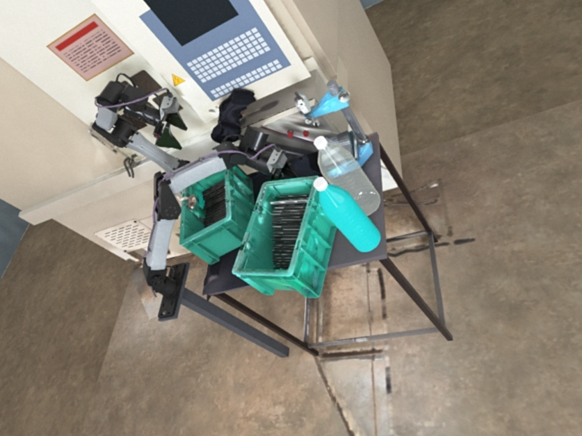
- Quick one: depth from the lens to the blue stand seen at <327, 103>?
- 1.22 m
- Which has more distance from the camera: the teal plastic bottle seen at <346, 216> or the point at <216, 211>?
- The point at <216, 211>
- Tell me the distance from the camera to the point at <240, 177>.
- 1.59 m
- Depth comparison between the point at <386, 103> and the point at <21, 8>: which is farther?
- The point at <386, 103>
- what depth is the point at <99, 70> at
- 1.58 m
